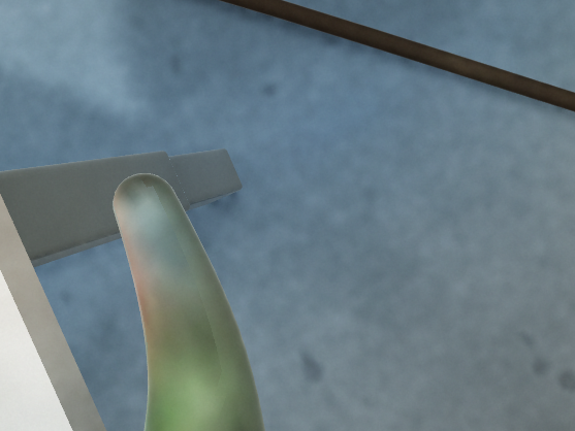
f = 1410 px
- i need the depth for the surface at <220, 401>
(in inches) Leave out the unit.
= 7.7
- The surface at <184, 259> or the surface at <26, 203>: which one is nearer the camera?
= surface at <184, 259>
- How much distance separates the camera from the surface at <240, 353> (inches)? Leave out the unit.
= 8.0
- Are the camera and the surface at <224, 320> separated by more than 18 in? (yes/no)
= No
- Need depth of the surface at <1, 427> from the camera. (in inches) Leave out the unit.
= 8.4
